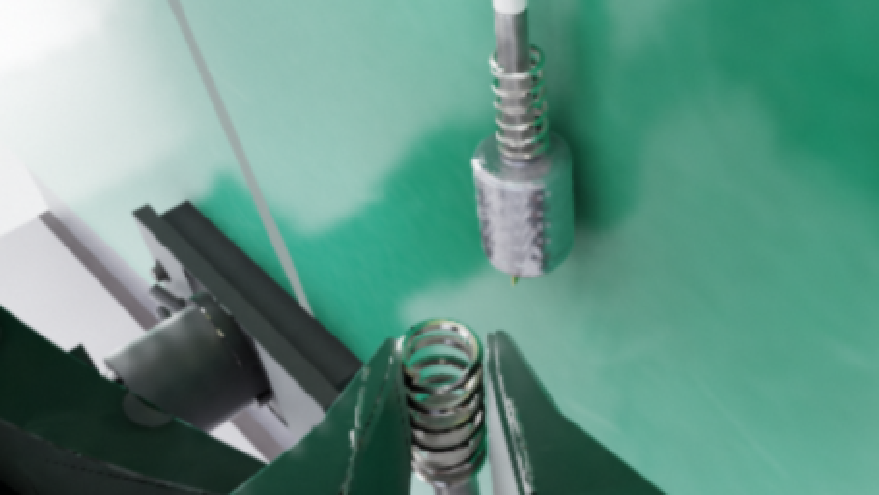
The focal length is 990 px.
> The grey metal cylinder seen at (516, 207): how far in front of the fingers, along the direction the hand points (inches)? Return JSON.
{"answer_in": 2.7}
> can u tell if the grey metal cylinder seen at (516, 207) is left or right of gripper
Return JSON.
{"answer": "right"}
